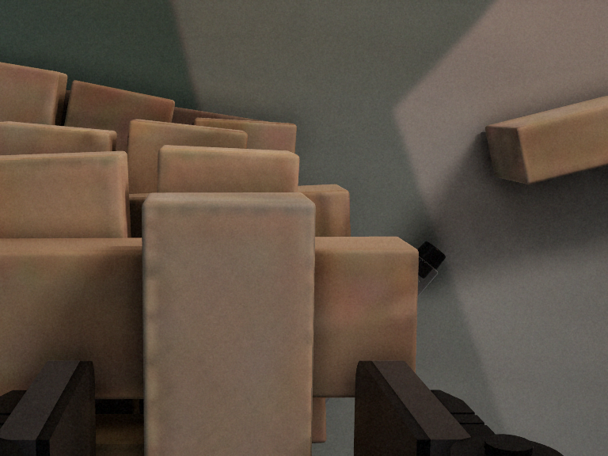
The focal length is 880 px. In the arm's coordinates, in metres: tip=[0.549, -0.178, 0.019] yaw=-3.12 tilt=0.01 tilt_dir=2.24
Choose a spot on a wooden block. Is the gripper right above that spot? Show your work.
Wooden block: at (563, 134)
Spot straight below the gripper: (225, 413)
Offset right in the image ~ 0.086 m
Offset up in the image ~ 0.042 m
Image right, in the arm's axes = (cos(yaw), sin(yaw)) = (cos(-3.12), sin(-3.12)) = (-1.000, -0.022)
Image up, in the arm's axes = (-sin(yaw), cos(yaw)) = (0.022, -1.000)
Move = offset right * image right + offset up * image up = 0.086 * (-1.000, -0.022) + 0.042 * (0.022, -1.000) = (-0.085, -0.044) m
Target = tip + move = (0.549, -0.178) + (-0.085, -0.044) = (0.464, -0.222) m
Distance to move = sqrt((-0.085)**2 + (-0.044)**2) = 0.096 m
Lined up (within 0.02 m)? 0.096 >= 0.02, so no
